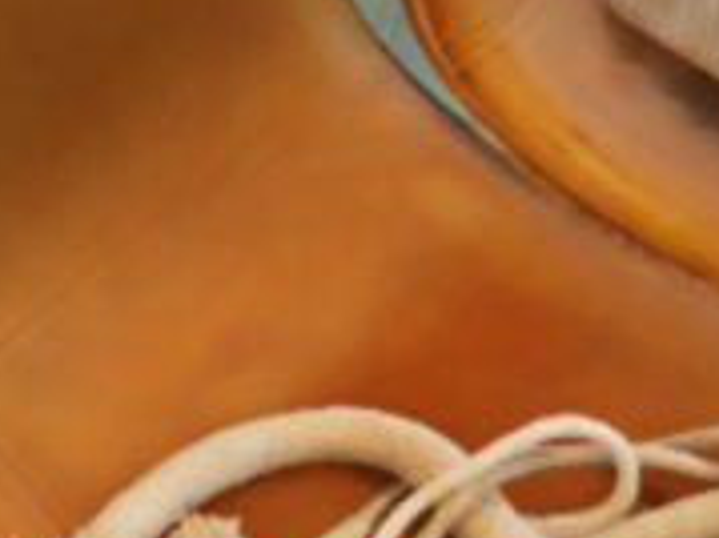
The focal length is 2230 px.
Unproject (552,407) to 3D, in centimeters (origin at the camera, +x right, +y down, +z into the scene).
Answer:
(6.5, 4.7, 75.4)

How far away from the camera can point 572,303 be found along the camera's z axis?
0.776 m

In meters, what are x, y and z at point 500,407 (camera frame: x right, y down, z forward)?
(0.048, 0.047, 0.758)

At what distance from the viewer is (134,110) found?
770mm

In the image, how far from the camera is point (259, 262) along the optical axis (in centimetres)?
78.9

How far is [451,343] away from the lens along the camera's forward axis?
778mm

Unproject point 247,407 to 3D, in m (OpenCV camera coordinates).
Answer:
(-0.039, 0.048, 0.773)

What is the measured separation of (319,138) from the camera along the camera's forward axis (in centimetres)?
80.0

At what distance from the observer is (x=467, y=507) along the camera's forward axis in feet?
2.271

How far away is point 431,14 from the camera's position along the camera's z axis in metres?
0.812

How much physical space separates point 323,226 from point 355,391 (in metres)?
0.062

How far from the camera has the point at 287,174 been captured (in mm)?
796

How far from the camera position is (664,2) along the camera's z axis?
0.838m
